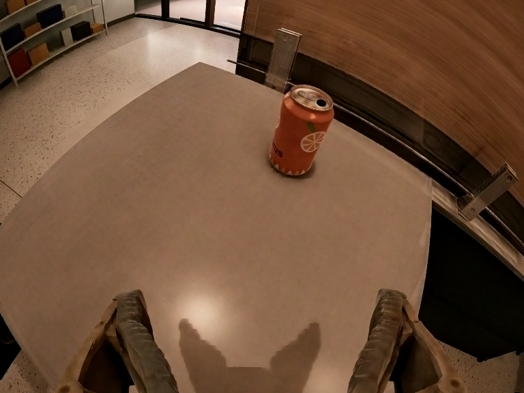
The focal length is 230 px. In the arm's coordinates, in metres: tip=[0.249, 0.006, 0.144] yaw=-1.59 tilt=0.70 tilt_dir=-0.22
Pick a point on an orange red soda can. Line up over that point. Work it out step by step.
Orange red soda can: pixel (300, 126)
Going straight down, the gripper lands at: (242, 314)
Error right in the picture ≈ 0.051 m
Error up in the picture ≈ 0.194 m
Picture right, in the arm's axes = (cos(yaw), sin(yaw)) = (cos(-1.59), sin(-1.59)) = (-0.019, -1.000)
Picture up, in the arm's axes = (-sin(yaw), cos(yaw)) = (1.000, -0.019)
Move = error right × picture right + error up × picture up = 0.051 × (-0.019, -1.000) + 0.194 × (1.000, -0.019) = (0.193, -0.055) m
New position = tip + move = (0.249, 0.006) + (0.193, -0.055) = (0.442, -0.049) m
Length of the move = √(0.193² + (-0.055)²) = 0.201 m
Lined up to begin with (within 0.02 m)? 0.201 ≥ 0.02, so no
